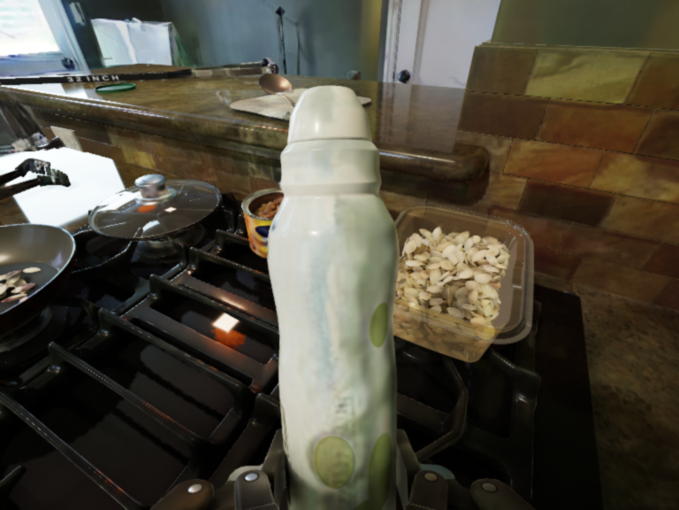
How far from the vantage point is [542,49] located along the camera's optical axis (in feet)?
1.188

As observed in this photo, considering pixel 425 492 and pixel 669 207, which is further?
pixel 669 207

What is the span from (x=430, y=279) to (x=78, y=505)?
0.369 metres

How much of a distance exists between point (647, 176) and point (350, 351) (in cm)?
45.6

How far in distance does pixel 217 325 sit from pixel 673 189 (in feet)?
1.847

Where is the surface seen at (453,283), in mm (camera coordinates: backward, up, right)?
(-326, -29, 114)

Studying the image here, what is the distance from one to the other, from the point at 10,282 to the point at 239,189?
0.410 metres

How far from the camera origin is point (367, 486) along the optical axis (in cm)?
12.9

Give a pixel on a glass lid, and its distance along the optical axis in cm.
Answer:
(156, 216), 47.1 cm

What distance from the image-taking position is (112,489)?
0.222 metres

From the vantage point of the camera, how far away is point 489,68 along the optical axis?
1.290 feet

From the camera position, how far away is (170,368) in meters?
0.361

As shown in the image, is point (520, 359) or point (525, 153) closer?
point (520, 359)

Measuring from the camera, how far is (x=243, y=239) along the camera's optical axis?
460mm

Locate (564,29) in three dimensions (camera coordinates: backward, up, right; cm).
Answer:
(-35.5, 24.6, 24.6)

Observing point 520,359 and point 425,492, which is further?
point 520,359

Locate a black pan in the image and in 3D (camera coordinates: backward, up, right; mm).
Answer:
[50,243], at (-411, 14, -366)

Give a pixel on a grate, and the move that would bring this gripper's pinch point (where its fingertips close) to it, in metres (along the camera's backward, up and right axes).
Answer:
(518, 469), offset (-0.094, -0.075, 0.143)

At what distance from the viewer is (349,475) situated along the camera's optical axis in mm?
126

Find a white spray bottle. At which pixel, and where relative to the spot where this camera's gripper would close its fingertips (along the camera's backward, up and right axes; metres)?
(325, 261), offset (0.059, 0.094, -0.005)

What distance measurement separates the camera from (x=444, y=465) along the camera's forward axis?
286 millimetres
